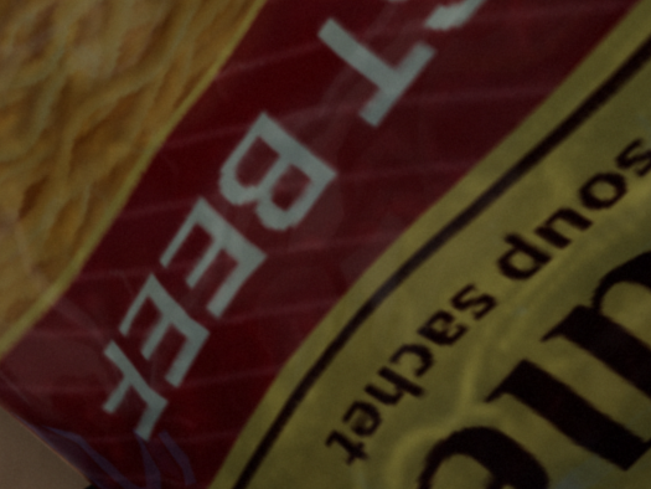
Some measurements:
Depth estimate for the spot at pixel (171, 480), please. About 7 cm
Estimate how far from the lens the spot at pixel (222, 245) is. About 6 cm
depth from camera for the spot at pixel (78, 189) About 7 cm
Work out how far the spot at pixel (78, 189) is from the spot at pixel (171, 480). About 3 cm
the depth at the spot at pixel (117, 61)? About 7 cm
What's the z-distance of the spot at pixel (256, 330) from the camera? About 6 cm
